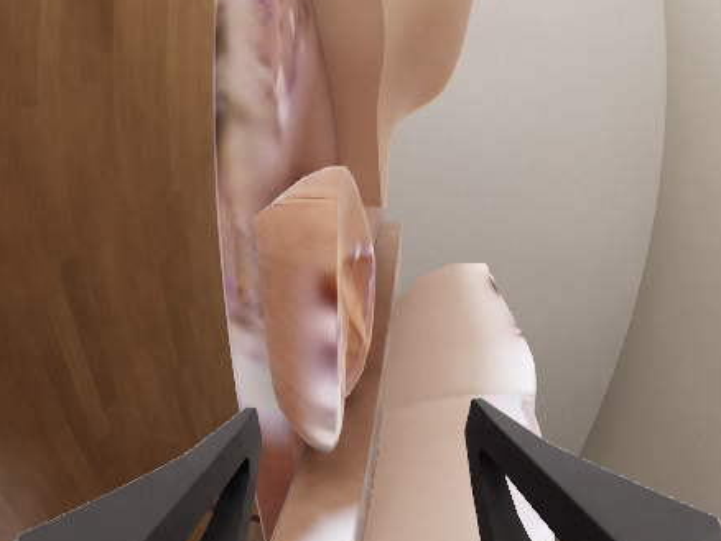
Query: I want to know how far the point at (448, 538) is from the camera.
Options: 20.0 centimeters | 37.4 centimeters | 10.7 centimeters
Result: 20.0 centimeters
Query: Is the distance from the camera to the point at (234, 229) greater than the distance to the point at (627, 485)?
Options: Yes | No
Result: Yes
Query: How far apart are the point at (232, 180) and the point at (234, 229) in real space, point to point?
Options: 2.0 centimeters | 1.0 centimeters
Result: 2.0 centimeters
